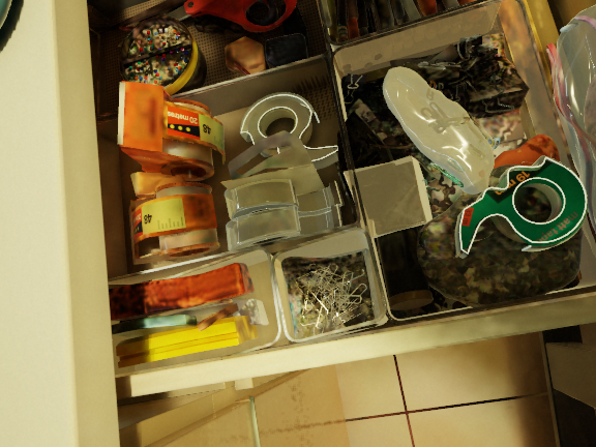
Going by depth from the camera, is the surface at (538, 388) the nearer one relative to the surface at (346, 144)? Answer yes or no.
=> no
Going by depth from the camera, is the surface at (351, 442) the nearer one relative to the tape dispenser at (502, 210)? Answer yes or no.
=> no
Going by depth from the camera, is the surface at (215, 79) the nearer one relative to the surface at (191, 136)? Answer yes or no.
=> no
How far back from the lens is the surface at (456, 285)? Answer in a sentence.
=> It's 33.3 centimeters away.
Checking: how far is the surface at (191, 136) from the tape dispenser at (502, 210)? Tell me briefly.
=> Close to 24.2 centimeters.
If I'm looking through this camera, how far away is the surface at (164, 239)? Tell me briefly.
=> Approximately 37.1 centimeters.
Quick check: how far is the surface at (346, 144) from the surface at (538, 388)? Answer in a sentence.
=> They're about 88.1 centimeters apart.
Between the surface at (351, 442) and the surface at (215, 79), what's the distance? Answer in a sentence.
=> I get 88.7 centimeters.
